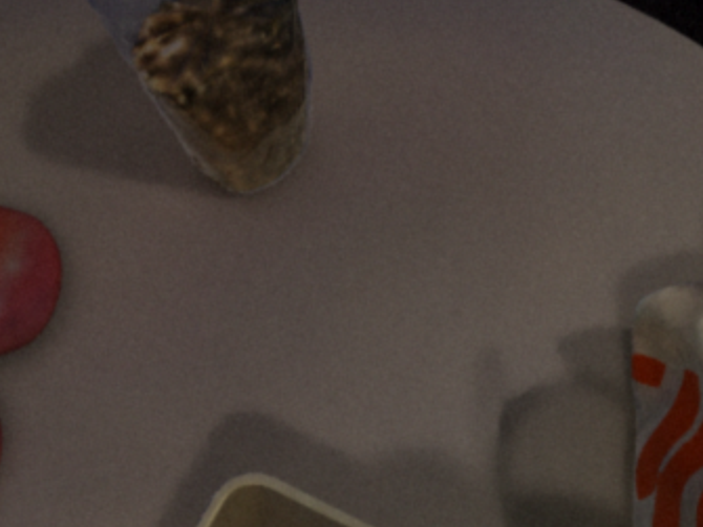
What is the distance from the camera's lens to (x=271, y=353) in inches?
41.14

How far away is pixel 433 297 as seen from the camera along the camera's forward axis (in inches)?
42.34

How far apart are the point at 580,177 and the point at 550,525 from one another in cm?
28.0

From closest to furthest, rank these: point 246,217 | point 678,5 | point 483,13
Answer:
point 246,217 < point 483,13 < point 678,5

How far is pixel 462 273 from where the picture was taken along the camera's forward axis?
42.76 inches

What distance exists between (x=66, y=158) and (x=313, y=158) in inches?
7.42

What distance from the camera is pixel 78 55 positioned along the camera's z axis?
3.755ft

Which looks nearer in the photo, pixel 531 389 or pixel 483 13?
pixel 531 389

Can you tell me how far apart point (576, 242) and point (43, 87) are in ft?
1.40

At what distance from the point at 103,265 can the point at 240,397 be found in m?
0.14

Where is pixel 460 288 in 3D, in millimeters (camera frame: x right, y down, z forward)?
(81, 19, 1080)

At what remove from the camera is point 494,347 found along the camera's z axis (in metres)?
1.06

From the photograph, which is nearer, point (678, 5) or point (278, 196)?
point (278, 196)

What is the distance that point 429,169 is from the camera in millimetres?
1124

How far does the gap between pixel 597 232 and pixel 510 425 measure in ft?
0.57

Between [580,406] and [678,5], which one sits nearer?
[580,406]

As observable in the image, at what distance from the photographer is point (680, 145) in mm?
1152

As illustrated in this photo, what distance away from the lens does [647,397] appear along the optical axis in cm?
99.5

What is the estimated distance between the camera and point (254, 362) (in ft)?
3.42

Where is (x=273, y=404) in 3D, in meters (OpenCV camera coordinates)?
(-0.055, 0.099, 1.028)

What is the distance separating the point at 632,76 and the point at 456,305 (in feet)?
0.84

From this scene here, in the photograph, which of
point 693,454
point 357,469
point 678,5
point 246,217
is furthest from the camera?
point 678,5

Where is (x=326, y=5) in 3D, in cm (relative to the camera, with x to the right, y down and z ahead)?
(-2.0, -21.0, 118.5)
